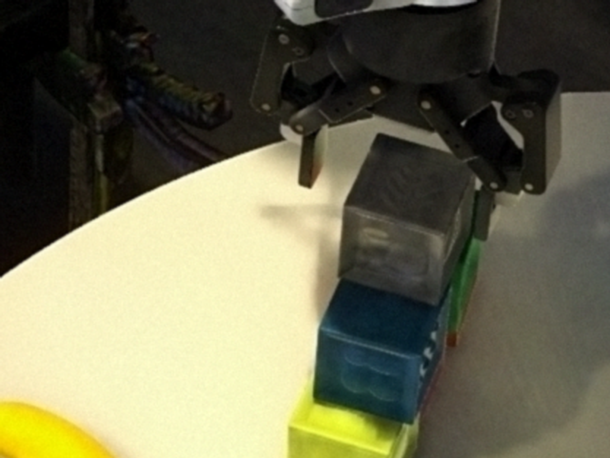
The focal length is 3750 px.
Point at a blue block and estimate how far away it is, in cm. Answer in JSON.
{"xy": [373, 357], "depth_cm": 186.5}
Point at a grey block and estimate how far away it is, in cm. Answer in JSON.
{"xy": [404, 204], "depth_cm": 185.0}
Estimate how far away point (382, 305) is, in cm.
187.4
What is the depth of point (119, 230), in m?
2.039
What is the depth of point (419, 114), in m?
1.805
